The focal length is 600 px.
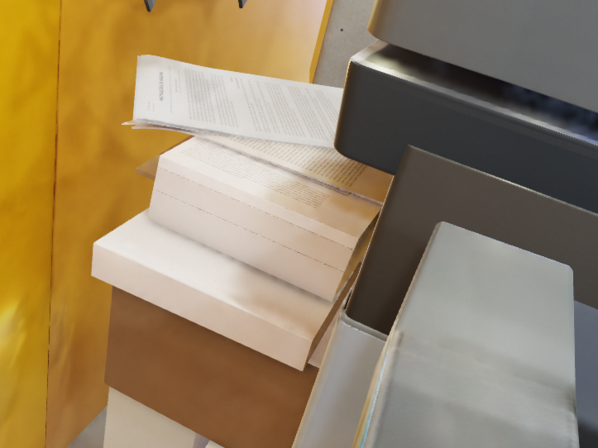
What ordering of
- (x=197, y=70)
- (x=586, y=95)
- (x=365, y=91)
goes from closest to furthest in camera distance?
(x=586, y=95)
(x=365, y=91)
(x=197, y=70)

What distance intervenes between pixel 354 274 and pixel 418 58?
0.930 feet

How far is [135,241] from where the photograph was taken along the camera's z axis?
605 millimetres

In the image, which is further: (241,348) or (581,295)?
(241,348)

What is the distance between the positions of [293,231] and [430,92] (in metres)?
0.225

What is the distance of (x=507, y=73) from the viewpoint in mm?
380

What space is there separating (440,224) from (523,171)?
0.079m

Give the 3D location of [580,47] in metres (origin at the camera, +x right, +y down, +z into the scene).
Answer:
(0.165, -0.104, 0.358)

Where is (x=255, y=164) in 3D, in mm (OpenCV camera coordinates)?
(-46, -62, 630)

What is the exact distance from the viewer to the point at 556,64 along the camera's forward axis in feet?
1.204

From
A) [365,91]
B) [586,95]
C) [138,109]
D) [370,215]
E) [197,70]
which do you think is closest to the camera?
[586,95]

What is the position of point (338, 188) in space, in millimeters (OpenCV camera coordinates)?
(41, -37, 628)

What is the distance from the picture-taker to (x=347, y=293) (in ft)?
2.252

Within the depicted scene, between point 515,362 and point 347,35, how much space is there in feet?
2.619

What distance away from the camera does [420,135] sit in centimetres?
40.6

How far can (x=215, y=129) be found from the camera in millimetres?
655

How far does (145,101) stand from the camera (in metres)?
0.665

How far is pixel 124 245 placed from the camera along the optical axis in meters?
0.595

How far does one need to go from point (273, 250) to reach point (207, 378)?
0.532ft

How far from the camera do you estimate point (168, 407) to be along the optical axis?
68.3 centimetres

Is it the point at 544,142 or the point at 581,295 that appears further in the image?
the point at 581,295

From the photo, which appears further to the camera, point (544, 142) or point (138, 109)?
point (138, 109)

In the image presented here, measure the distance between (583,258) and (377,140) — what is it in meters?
0.154
